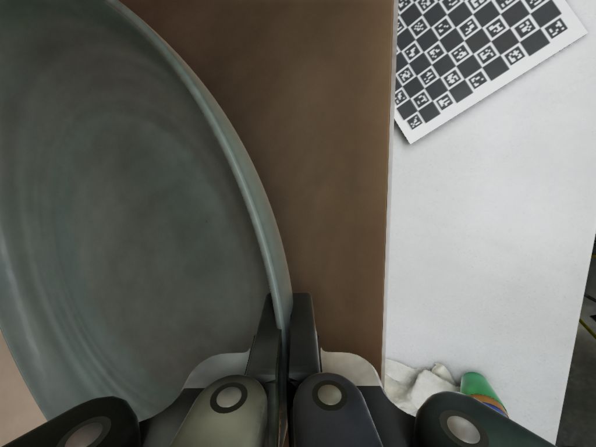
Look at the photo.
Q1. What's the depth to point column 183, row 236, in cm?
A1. 11.6 cm.

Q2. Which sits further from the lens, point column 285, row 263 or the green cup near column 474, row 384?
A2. The green cup near column 474, row 384.

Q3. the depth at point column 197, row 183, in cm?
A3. 10.7 cm.

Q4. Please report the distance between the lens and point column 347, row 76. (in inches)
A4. 3.2 in.

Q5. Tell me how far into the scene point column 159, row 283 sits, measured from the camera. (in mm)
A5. 130 mm.

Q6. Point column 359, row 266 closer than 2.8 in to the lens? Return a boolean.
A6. False

